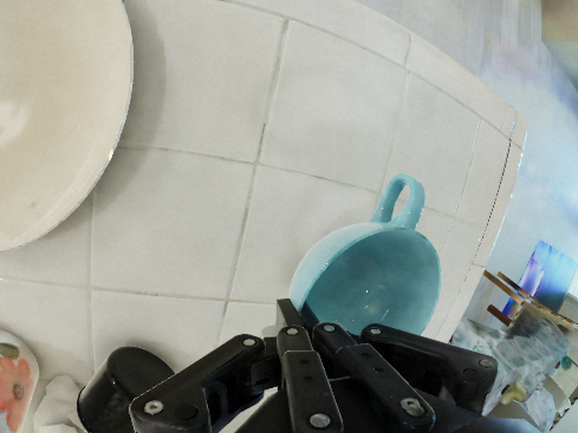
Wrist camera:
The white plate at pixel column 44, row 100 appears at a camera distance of 152 mm.
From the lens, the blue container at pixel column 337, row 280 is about 218 mm away.
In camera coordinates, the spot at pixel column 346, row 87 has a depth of 233 mm.
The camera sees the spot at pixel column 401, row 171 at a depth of 273 mm.
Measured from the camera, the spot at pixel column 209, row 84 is 198 mm away.
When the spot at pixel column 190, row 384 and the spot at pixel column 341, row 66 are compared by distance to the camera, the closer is the spot at pixel column 190, row 384.
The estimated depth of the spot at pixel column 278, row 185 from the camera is 237 mm.
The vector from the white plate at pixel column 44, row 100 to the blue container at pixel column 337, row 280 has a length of 230 mm.
